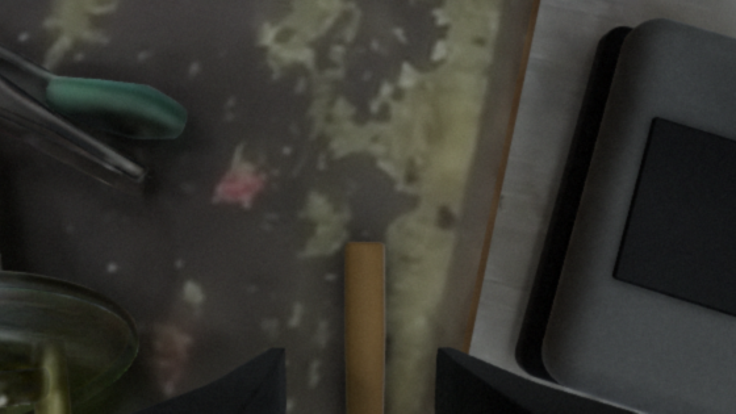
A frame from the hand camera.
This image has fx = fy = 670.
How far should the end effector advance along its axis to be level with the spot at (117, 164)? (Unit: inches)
About 1.2 inches.
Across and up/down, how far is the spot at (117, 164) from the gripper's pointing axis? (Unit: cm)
5.0 centimetres left, 3.3 centimetres up.
